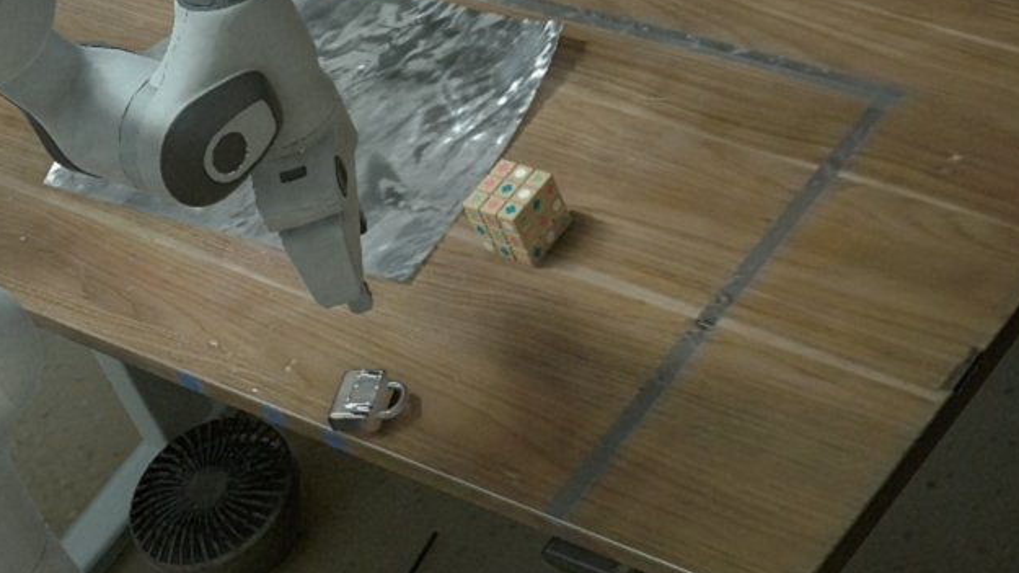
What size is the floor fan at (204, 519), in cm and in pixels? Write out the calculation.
True size ≈ 20.6 cm
Edges: (150, 563), (293, 449)
Apparent size = √((293 − 150)² + (563 − 449)²) = 183 px
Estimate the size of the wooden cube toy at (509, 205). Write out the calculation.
True size ≈ 7.8 cm
Edges: (481, 181), (553, 243)
Apparent size = √((553 − 481)² + (243 − 181)²) = 95 px
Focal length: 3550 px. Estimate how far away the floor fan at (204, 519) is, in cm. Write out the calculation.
Depth = focal length × true size / apparent size = 3550 × 20.6 / 183 = 399.6 cm
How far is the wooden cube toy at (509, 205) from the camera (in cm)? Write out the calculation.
Depth = focal length × true size / apparent size = 3550 × 7.8 / 95 = 291.5 cm
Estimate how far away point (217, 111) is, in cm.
257.3
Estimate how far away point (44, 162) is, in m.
3.232
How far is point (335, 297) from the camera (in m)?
2.680
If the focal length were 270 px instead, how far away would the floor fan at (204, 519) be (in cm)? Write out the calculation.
Depth = focal length × true size / apparent size = 270 × 20.6 / 183 = 30.4 cm
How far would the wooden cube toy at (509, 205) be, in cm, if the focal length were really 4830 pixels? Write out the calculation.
Depth = focal length × true size / apparent size = 4830 × 7.8 / 95 = 396.6 cm
